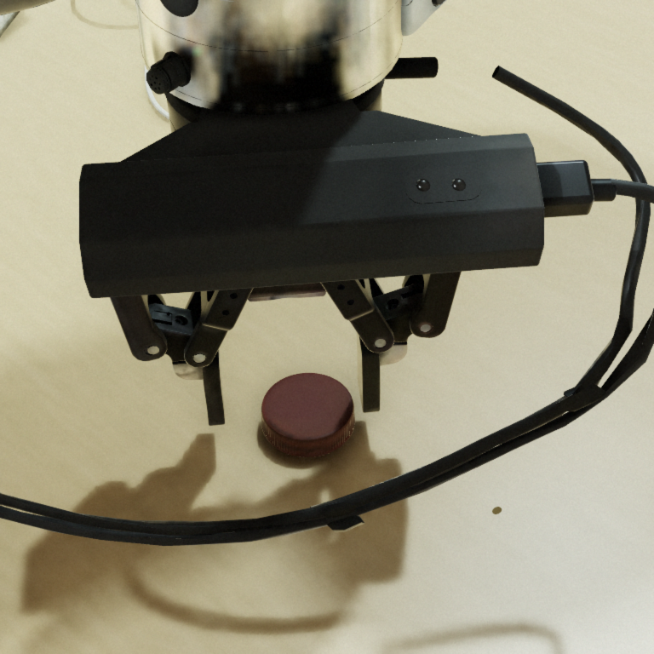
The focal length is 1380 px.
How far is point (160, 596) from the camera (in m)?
0.541
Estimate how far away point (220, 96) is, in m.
0.434
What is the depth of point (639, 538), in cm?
55.7
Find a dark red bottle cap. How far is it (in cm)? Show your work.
Location: (295, 410)
Opposite edges: (261, 415), (355, 415)
Apparent span = 355 − 261 = 94 px
True span ≈ 4.0 cm
Depth = focal length × true span / apparent span = 1380 × 4.0 / 94 = 58.7 cm
